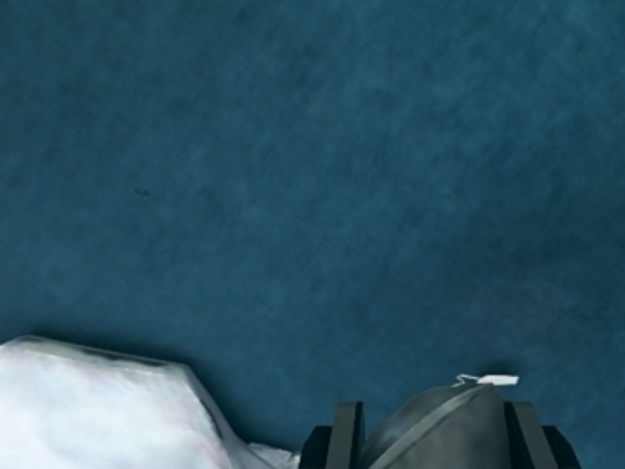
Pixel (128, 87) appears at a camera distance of 17.4 cm.
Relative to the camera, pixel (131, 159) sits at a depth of 19.0 cm.
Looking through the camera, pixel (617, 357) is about 18.8 cm away.
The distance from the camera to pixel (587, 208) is 15.4 cm.
